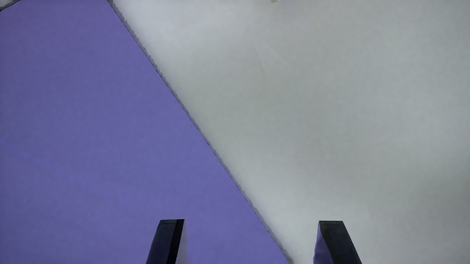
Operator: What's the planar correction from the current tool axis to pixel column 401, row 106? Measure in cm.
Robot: 8.3 cm right, 0.8 cm up.
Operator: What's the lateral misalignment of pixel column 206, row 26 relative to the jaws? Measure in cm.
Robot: 1.6 cm left.
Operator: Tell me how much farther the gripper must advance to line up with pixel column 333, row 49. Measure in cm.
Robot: Approx. 9.4 cm.
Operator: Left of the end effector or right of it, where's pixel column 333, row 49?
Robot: Right.
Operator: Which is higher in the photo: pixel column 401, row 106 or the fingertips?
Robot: Pixel column 401, row 106.
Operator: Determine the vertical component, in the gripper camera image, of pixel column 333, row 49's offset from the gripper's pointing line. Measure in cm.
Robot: 4.0 cm up.
